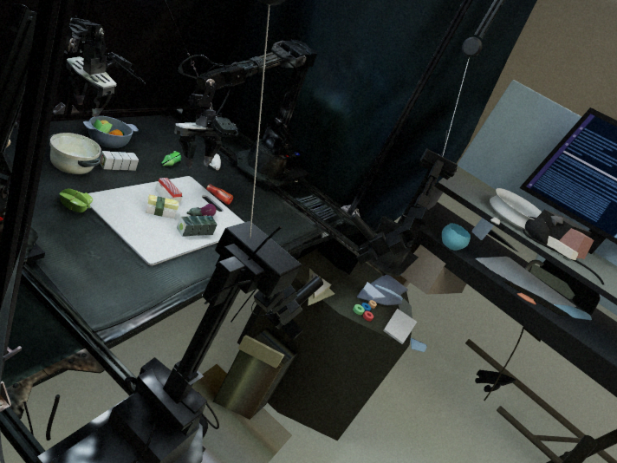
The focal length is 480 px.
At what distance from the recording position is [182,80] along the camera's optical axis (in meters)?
1.735

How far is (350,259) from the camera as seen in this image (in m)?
1.792

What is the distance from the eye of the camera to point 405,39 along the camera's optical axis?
145.3 cm

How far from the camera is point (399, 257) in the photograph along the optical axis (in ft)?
4.786

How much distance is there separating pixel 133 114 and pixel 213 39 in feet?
1.333

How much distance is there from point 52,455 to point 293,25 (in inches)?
56.71

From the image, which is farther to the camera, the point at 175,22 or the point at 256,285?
the point at 175,22

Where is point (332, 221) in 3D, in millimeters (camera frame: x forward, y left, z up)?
(1627, -82, 35)

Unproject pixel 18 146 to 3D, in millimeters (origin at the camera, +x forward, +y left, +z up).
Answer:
(496, 301, 88)

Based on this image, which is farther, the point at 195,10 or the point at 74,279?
the point at 195,10

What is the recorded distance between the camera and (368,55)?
153.9 centimetres

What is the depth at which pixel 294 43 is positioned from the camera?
55.63 inches

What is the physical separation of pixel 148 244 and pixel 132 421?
511 mm

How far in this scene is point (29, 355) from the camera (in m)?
0.793

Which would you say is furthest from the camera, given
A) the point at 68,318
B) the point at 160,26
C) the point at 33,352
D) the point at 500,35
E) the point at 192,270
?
the point at 160,26

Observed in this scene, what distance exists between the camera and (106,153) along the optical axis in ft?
4.259

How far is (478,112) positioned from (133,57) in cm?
109.9
